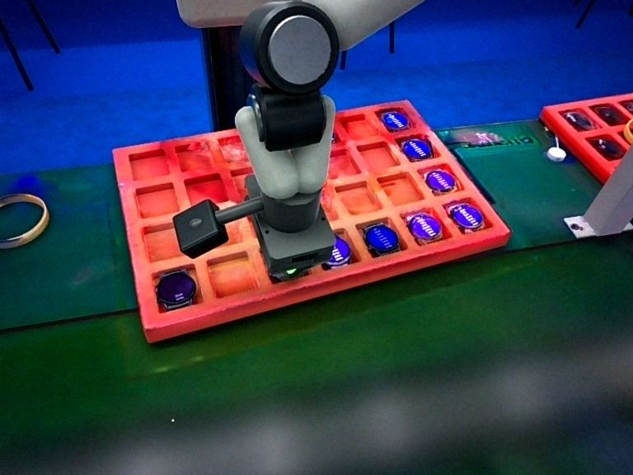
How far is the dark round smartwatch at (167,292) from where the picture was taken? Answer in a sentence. The distance between the lens and the dark round smartwatch at (167,292) is 53.9 cm.
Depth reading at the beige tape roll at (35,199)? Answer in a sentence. The distance from the camera to the beige tape roll at (35,199) is 63.6 cm.
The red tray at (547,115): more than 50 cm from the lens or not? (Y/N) Y
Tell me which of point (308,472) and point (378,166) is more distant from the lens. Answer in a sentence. When point (308,472) and point (378,166) are compared by camera distance, the farther is point (378,166).
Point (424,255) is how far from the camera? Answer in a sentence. The distance from the camera to point (424,255) is 59.3 cm.
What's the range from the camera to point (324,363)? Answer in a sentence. The camera's distance to point (324,363) comes out to 53.0 cm.
